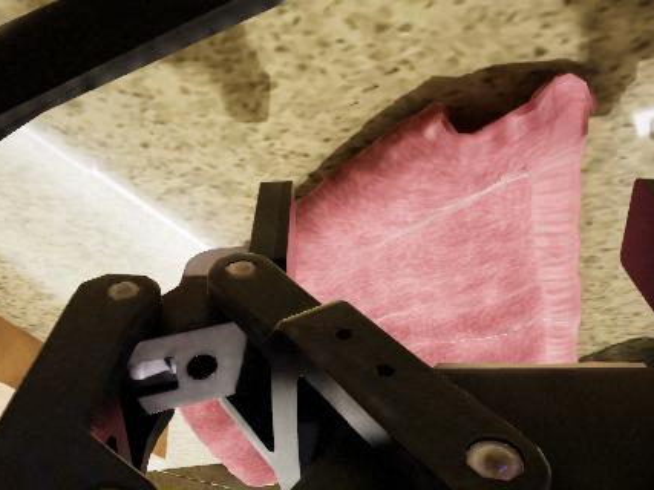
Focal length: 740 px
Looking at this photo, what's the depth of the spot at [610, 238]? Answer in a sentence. Looking through the camera, the spot at [610, 238] is about 23.8 cm away.
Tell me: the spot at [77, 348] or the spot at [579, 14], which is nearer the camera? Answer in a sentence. In this photo, of the spot at [77, 348] and the spot at [579, 14], the one closer to the camera is the spot at [77, 348].
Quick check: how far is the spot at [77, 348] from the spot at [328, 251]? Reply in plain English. Straight-line distance, the spot at [77, 348] to the spot at [328, 251]: 11.4 cm.
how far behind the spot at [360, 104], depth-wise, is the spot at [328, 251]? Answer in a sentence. Along the optical axis, the spot at [328, 251] is offset behind the spot at [360, 104] by 3.4 cm.
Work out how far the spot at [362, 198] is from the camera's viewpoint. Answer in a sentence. The spot at [362, 198] is at a depth of 18.5 cm.
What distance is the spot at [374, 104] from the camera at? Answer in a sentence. The range from the camera to the spot at [374, 104] is 17.5 cm.
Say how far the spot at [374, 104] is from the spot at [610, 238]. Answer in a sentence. Taking depth into account, the spot at [374, 104] and the spot at [610, 238] are 10.6 cm apart.
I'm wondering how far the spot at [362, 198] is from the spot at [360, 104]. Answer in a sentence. The distance separating the spot at [360, 104] and the spot at [362, 198] is roughly 2.4 cm.
